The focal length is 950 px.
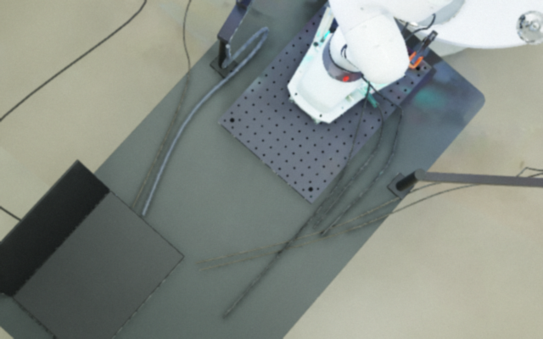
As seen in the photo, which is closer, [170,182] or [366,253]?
[170,182]

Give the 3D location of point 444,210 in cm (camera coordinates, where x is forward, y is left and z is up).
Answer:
(315.9, -57.4, -13.7)

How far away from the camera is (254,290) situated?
2275mm

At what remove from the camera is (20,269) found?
2.167m

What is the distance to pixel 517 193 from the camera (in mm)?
3182

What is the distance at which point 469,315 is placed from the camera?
3114mm

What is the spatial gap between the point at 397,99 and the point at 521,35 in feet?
1.372

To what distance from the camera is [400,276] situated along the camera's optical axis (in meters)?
3.118

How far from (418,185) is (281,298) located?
1.037 m

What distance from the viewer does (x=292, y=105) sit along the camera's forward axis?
2.327 meters

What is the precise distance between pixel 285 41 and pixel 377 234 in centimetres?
99.1

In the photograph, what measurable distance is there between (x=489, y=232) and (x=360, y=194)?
989 mm

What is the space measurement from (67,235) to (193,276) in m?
0.314

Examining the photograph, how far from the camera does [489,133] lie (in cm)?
320.6

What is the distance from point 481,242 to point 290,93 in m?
1.162

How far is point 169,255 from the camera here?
2.255 meters

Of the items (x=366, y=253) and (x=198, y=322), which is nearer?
(x=198, y=322)

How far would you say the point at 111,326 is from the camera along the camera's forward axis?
2225mm

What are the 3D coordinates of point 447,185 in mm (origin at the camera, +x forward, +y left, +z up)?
(3172, -588, -52)

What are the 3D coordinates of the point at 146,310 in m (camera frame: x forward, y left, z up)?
(2.253, 0.297, -0.335)

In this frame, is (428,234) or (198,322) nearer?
(198,322)
